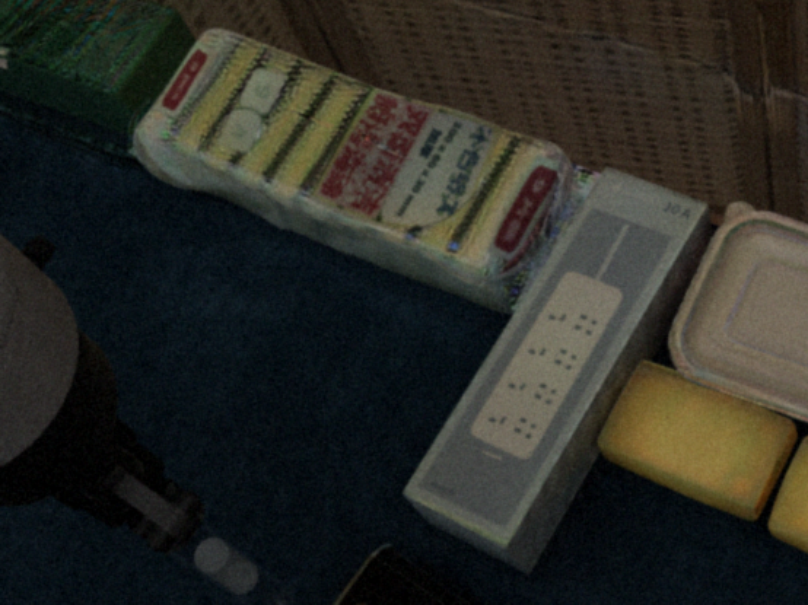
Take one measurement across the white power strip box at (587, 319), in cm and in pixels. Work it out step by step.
Real size ≈ 26.5 cm
Opposite edges: (462, 539), (663, 187)
Size in the image = √((663 - 462)² + (539 - 187)²) = 405 px
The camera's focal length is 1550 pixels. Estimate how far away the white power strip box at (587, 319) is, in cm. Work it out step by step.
Depth = focal length · real size / size in the image = 1550 · 26.5 / 405 = 101.4 cm
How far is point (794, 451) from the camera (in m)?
0.989
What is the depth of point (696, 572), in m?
0.964
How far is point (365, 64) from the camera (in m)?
1.792
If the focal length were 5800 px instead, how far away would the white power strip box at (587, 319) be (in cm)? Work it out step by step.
Depth = focal length · real size / size in the image = 5800 · 26.5 / 405 = 379.5 cm
